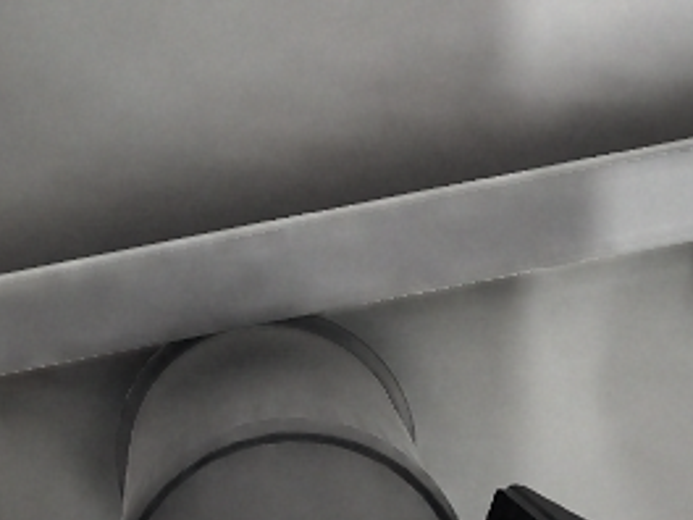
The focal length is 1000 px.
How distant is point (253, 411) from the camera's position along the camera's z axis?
109mm

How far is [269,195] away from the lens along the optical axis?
0.156 meters

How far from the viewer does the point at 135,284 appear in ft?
0.408

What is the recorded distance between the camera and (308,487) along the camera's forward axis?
0.311ft

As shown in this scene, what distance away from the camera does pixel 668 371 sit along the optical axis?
0.535 feet

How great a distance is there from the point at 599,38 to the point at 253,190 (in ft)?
0.190

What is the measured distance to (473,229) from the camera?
0.130m

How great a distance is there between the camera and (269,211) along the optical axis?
0.157 meters

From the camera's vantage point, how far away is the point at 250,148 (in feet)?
0.509

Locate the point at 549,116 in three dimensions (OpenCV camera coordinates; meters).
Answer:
(0.031, -0.022, 0.161)

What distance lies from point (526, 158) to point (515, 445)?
4.5 cm

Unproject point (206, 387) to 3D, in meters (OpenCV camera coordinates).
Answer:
(-0.018, 0.016, 0.124)

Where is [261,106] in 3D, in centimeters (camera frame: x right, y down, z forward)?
(-1.3, -2.4, 15.4)

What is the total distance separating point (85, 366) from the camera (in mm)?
149
